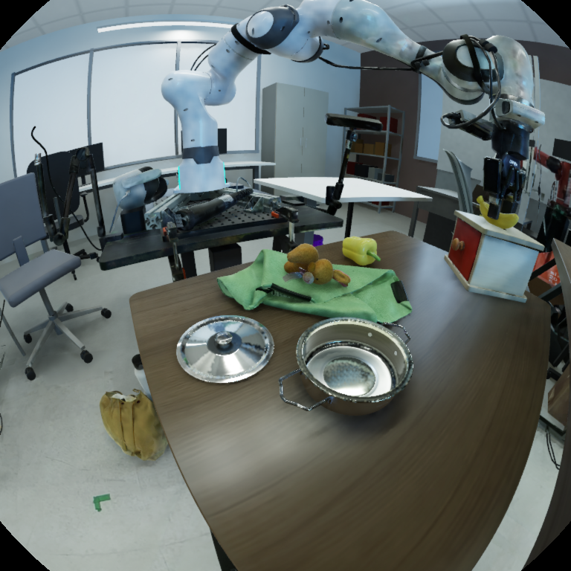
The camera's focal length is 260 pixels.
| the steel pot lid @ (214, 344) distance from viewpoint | 24 cm. |
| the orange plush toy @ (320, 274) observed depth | 31 cm. |
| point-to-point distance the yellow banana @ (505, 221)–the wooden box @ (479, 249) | 9 cm. |
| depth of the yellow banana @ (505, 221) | 32 cm. |
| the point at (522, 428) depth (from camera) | 14 cm. |
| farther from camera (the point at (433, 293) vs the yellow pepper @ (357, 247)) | The yellow pepper @ (357, 247). |
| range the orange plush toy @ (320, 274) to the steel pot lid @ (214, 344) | 15 cm. |
